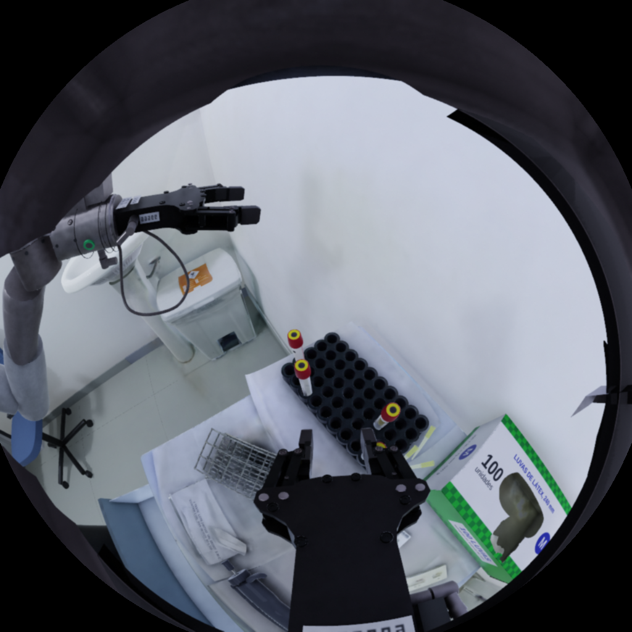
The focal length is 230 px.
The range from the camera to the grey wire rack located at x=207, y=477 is 19.3 cm.
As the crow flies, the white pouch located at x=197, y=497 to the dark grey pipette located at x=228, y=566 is 9.8 cm.
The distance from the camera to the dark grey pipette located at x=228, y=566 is 13.9 cm.
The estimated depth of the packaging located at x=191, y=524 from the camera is 17.6 cm.
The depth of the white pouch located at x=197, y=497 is 20.3 cm.
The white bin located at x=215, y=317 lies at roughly 97.1 cm from the camera.
